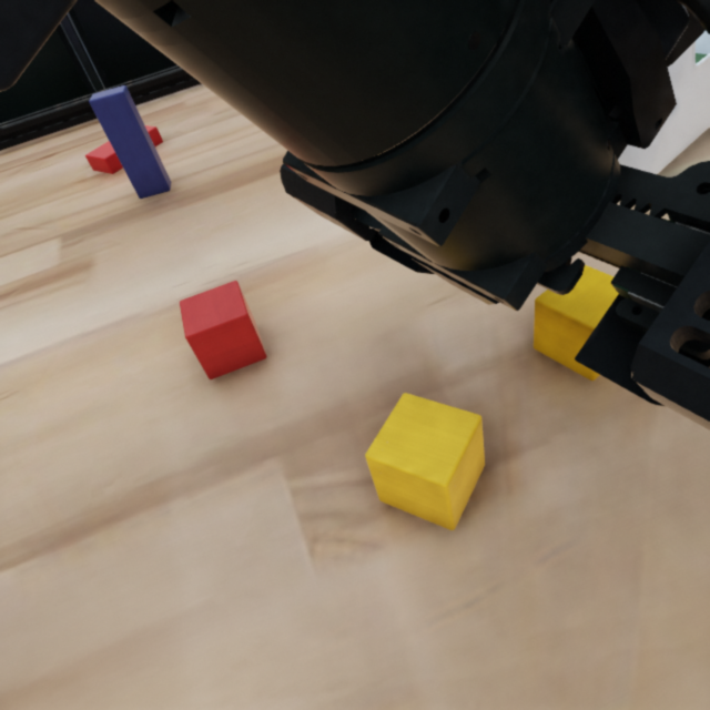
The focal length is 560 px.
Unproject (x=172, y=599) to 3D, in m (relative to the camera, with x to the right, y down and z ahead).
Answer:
(-0.064, 0.086, 0.195)

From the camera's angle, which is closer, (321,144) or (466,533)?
(321,144)

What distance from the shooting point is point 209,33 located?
0.245ft

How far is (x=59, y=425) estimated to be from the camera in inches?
10.64

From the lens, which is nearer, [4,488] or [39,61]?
[4,488]

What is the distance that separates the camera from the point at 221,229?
37.5cm

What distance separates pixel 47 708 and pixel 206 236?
272mm

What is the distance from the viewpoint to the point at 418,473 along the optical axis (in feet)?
0.58

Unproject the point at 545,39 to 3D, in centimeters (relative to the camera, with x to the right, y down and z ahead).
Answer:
(3.3, -5.5, 9.6)

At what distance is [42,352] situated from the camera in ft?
1.04

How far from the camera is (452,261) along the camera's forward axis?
5.46 inches

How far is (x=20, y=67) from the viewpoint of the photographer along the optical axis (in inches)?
3.20

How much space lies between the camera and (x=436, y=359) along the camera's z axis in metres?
0.25

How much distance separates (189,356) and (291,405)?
7.2 centimetres

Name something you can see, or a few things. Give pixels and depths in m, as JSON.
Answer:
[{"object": "red cube", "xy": [208, 332], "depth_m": 0.252}, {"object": "yellow cube", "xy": [438, 440], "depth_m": 0.183}]

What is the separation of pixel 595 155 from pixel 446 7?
0.196 ft

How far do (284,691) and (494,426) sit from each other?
117 mm

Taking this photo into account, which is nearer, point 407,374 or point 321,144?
point 321,144
